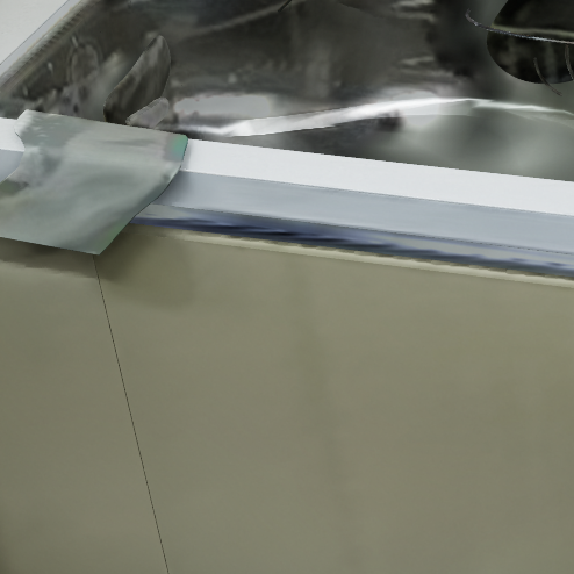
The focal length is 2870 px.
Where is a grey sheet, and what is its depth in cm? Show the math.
Location: (98, 199)
Endpoints: (78, 250), (101, 122)
Apparent size = √((101 - 78)² + (250 - 122)²) = 130 px
Actual size ≈ 13.4 cm
Distance from the camera = focal length · actual size / apparent size = 2870 · 13.4 / 130 = 295.8 cm
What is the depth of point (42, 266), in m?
3.014
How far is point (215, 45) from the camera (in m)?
3.273
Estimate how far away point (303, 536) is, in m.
3.100
